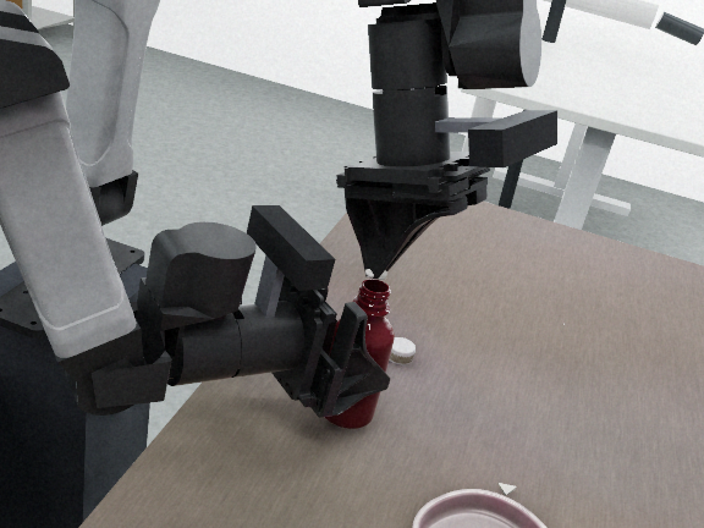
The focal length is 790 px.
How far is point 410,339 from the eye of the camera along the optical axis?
2.859 feet

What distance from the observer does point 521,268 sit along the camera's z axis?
1078mm

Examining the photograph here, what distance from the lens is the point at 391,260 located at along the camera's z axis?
2.104 ft

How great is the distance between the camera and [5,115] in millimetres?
413

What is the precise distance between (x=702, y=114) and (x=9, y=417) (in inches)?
73.01

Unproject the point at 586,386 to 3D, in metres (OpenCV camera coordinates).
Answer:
(0.253, 0.133, 0.856)

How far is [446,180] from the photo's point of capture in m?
0.567

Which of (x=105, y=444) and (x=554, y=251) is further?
(x=554, y=251)

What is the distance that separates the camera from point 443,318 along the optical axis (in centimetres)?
92.4

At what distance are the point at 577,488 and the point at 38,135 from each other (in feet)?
1.778

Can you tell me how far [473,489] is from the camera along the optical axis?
2.143ft

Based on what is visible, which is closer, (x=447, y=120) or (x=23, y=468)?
(x=447, y=120)

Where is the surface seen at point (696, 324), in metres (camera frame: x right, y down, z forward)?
(0.447, 0.079, 1.031)

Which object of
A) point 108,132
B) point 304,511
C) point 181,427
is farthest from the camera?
point 108,132

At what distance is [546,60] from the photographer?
230.4cm

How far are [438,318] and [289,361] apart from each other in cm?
33.3

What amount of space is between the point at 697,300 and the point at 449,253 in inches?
13.79

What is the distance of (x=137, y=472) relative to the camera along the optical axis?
62.6 cm

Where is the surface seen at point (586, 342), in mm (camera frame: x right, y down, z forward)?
(277, 93, 937)

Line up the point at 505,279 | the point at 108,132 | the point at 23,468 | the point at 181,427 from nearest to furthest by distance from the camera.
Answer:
the point at 181,427
the point at 108,132
the point at 23,468
the point at 505,279

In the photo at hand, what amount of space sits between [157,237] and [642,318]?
0.696m

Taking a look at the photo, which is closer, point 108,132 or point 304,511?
point 304,511

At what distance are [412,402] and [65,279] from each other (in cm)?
39.2
